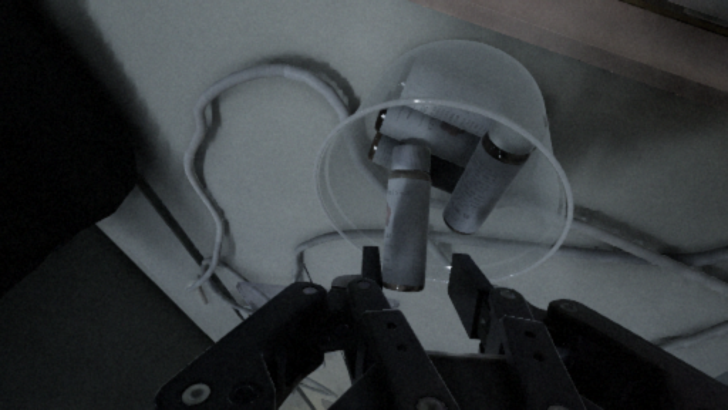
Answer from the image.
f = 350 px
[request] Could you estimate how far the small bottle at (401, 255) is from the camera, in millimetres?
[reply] The small bottle at (401, 255) appears at a camera distance of 182 mm.
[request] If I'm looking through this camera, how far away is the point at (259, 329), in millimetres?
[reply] Looking through the camera, the point at (259, 329) is about 93 mm away.
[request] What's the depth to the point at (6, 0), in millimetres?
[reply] From the lens, the point at (6, 0) is about 222 mm away.
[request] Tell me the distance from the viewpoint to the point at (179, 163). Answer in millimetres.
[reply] The point at (179, 163) is at a depth of 323 mm.
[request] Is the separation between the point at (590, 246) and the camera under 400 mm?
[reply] Yes
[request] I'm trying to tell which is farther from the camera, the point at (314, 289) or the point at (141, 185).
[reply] Of the point at (314, 289) and the point at (141, 185), the one farther from the camera is the point at (141, 185).
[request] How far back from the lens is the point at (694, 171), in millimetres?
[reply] The camera sees the point at (694, 171) at a depth of 186 mm.
